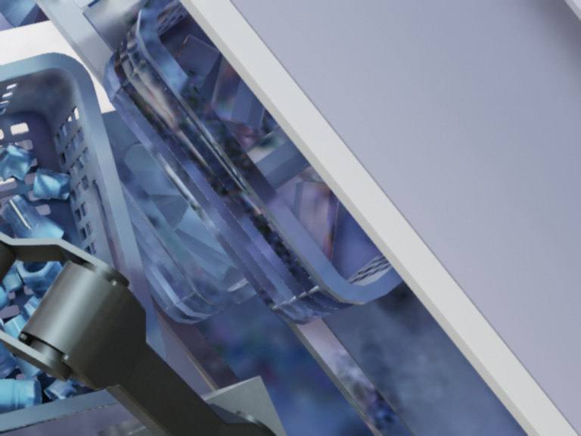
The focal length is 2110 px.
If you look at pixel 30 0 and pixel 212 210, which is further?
pixel 30 0

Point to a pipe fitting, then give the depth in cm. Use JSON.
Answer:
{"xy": [10, 166], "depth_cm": 199.0}

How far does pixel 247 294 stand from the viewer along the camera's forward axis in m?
2.134

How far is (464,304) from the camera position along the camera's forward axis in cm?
156.8

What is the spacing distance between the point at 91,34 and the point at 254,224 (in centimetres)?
27.7

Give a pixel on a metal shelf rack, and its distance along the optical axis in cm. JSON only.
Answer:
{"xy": [441, 295], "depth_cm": 156.5}

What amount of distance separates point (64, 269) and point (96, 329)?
50 millimetres

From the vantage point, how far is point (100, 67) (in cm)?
196.2

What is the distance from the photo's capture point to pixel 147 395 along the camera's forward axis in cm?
155.0

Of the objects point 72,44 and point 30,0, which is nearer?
point 72,44

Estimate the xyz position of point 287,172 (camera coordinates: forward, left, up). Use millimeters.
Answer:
(1937, 3, 42)

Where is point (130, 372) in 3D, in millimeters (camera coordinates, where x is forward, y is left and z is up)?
(1524, 115, -111)

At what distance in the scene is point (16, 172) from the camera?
6.543 feet

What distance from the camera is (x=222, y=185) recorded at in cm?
185.2

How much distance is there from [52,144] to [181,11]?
213 millimetres

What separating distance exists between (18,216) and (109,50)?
177mm

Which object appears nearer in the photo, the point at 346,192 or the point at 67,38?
the point at 346,192

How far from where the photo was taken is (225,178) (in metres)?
1.816

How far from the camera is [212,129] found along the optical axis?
5.719 ft
